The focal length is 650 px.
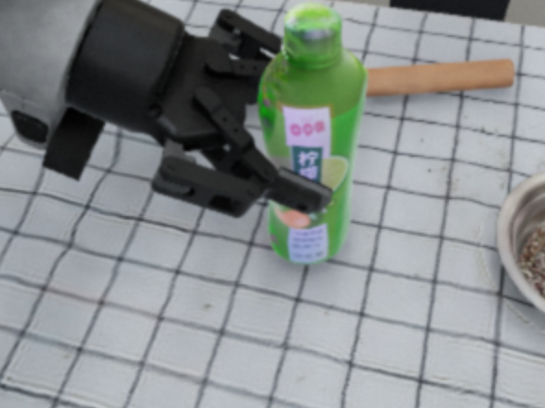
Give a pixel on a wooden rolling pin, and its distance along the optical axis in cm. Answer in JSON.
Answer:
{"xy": [405, 85], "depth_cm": 57.0}

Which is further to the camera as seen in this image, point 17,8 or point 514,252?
point 514,252

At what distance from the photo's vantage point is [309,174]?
0.390m

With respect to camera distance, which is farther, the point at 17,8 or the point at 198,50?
the point at 198,50

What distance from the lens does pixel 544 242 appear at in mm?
494

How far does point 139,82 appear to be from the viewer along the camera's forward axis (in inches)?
14.03

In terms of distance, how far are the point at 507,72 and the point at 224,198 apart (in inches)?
12.49

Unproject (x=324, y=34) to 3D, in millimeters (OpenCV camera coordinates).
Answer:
(26, -87, 327)

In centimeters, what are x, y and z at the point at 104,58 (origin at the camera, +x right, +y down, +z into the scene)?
(-9.1, -8.0, 35.0)

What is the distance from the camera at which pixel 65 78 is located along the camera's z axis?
1.164 ft

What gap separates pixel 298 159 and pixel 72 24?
0.144 meters

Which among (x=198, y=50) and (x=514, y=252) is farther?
(x=514, y=252)

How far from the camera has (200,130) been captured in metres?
0.376

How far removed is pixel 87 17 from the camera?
13.43 inches

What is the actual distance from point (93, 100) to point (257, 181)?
0.342 feet

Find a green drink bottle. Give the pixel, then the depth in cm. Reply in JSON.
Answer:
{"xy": [305, 128], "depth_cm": 35.7}

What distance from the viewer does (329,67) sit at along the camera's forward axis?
0.345 metres

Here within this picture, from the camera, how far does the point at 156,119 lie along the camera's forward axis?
1.211ft

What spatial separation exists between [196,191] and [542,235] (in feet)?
0.929
